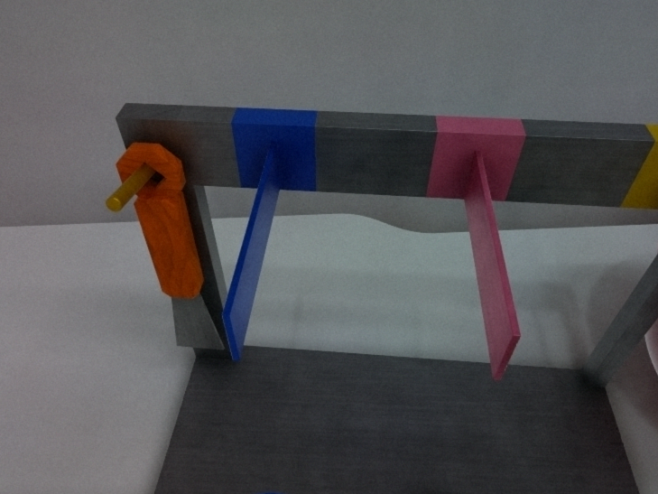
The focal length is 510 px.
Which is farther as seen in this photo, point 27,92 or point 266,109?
point 27,92

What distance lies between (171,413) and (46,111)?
0.192m

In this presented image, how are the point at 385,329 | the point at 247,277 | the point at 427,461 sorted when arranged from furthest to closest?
the point at 385,329 > the point at 427,461 > the point at 247,277

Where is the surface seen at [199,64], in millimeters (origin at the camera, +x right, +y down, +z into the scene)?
(-74, -103, 288)

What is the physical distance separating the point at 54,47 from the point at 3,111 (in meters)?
0.058

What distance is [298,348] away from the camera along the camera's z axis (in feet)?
0.956

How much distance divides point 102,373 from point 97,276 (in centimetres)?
7.5

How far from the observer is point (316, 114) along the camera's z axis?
0.173 m

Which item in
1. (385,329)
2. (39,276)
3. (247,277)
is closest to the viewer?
(247,277)

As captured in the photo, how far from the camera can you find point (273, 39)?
280 mm

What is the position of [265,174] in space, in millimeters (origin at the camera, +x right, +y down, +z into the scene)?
(-20, -23, 159)

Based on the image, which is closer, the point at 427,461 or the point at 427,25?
the point at 427,461

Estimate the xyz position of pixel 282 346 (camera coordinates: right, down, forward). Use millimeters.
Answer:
(-26, 57, 292)

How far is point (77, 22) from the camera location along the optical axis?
26.7 centimetres

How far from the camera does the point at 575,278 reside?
0.329 meters

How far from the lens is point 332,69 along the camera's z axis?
0.967 ft

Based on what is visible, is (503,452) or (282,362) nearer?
(503,452)

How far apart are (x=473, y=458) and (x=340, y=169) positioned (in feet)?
0.503

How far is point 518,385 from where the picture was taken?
0.266 meters

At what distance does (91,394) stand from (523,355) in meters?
0.237

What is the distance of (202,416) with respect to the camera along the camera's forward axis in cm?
25.3

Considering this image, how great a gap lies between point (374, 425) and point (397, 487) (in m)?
0.030

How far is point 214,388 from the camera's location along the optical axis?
0.264 m
